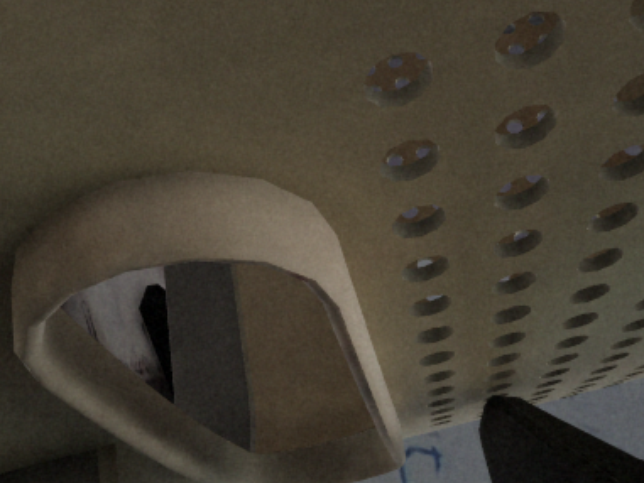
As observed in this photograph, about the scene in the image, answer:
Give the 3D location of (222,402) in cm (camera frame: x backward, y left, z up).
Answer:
(-24.3, 3.1, -5.0)

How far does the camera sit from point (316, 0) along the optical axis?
54mm

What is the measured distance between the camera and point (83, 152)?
61 mm

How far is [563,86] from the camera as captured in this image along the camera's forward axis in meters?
0.067

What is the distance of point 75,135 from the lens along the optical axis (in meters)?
0.059

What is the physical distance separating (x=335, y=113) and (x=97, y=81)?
0.74 inches

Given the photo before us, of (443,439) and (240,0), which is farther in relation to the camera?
(443,439)

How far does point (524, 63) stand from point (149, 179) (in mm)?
32

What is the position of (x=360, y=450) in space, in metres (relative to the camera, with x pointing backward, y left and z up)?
(-0.168, -0.008, -0.044)

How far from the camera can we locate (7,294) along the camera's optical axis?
7.4 cm

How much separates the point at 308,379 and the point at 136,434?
0.149 m

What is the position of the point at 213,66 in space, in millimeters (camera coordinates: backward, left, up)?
(-57, 8, 13)

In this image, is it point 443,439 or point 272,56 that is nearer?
point 272,56

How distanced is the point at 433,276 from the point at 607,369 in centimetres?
7.9

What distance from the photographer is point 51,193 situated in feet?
0.209

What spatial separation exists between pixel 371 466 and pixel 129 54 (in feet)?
0.421

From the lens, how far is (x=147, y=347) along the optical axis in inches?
13.44

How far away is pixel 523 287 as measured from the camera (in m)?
0.100

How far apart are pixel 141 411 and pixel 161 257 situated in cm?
4.2

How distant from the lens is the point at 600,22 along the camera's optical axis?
0.062 m
